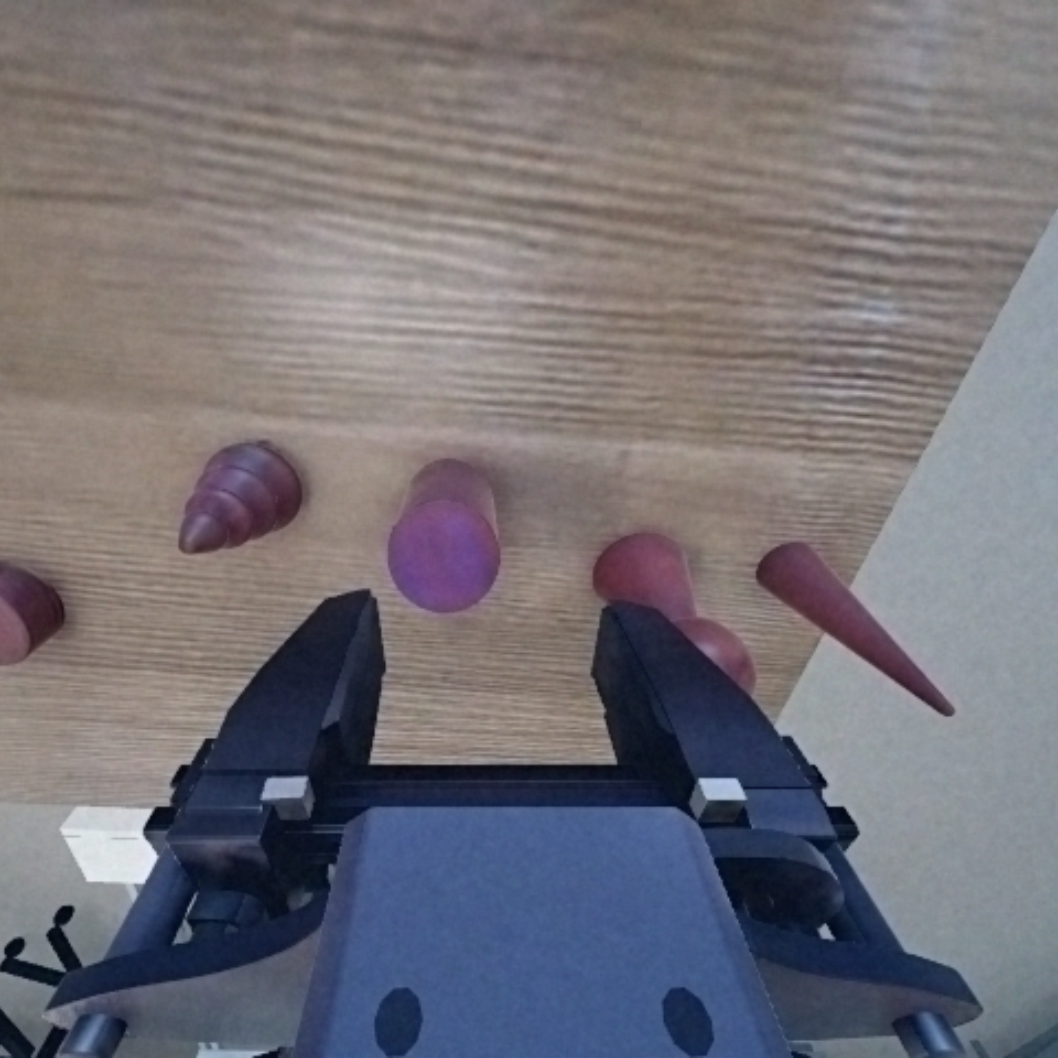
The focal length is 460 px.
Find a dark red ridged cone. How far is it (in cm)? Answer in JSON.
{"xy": [252, 494], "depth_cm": 14.9}
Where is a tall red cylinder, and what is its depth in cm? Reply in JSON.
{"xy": [457, 576], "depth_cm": 14.7}
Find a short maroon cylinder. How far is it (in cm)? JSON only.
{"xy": [16, 624], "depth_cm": 18.0}
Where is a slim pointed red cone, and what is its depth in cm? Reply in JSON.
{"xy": [785, 565], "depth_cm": 18.1}
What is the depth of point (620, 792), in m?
0.07
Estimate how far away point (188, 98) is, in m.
0.12
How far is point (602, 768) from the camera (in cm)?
7.2
